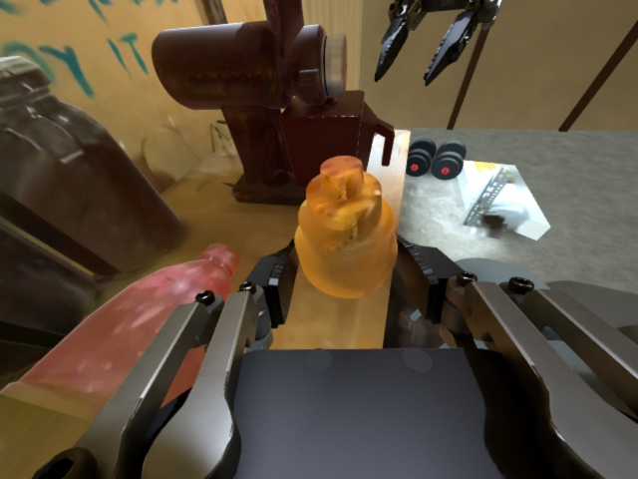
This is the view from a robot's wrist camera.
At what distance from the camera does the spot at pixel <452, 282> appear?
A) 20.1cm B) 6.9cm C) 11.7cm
B
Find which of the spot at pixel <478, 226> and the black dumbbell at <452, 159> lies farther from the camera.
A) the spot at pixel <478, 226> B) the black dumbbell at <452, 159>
B
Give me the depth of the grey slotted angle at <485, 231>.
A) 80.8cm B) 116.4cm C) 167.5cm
B
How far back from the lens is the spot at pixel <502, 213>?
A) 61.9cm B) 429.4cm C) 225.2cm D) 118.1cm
D
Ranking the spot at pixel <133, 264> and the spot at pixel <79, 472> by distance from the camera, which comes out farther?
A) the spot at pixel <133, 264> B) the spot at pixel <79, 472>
A
